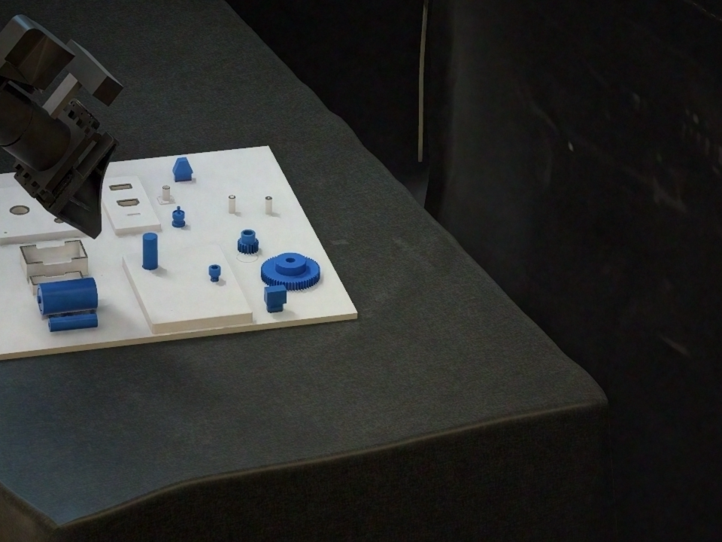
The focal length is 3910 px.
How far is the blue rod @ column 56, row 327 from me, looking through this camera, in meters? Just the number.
4.00
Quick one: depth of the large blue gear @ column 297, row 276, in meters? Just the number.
4.10
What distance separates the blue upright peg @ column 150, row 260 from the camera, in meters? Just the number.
4.09
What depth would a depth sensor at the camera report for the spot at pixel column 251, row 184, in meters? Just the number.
4.30
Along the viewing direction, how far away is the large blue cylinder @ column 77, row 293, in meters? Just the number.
4.02
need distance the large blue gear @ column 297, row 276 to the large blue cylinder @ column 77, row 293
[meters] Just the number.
0.24
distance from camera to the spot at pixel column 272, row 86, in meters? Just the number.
4.52
